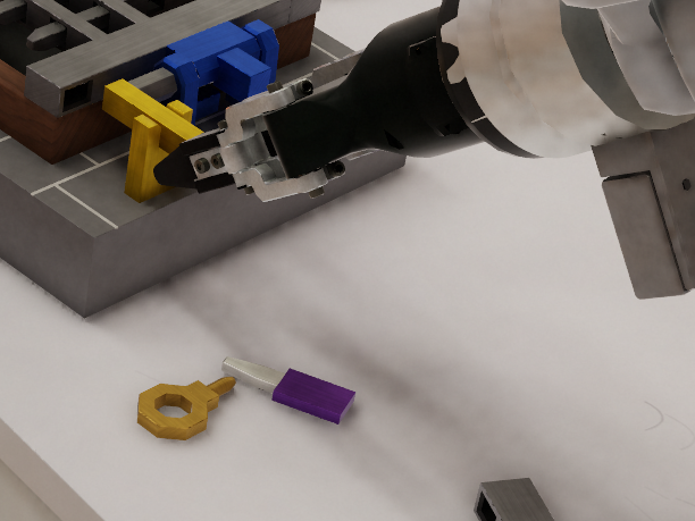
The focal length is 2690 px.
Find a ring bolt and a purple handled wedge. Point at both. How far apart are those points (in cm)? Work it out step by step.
Ring bolt: pixel (193, 401), depth ≈ 101.3 cm
Purple handled wedge: pixel (313, 392), depth ≈ 103.0 cm
Offset across the image ≈ 4.6 cm
Depth offset = 103.0 - 101.3 = 1.7 cm
Total distance = √(offset across the image² + depth offset²) = √(4.6² + 1.7²) = 4.9 cm
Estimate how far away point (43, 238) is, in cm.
105.2
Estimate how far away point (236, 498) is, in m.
0.982
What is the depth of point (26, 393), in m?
1.013
